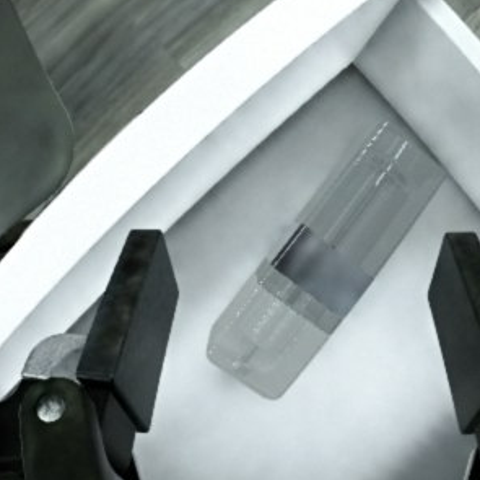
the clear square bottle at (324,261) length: 10 cm.
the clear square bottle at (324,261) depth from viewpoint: 21 cm.
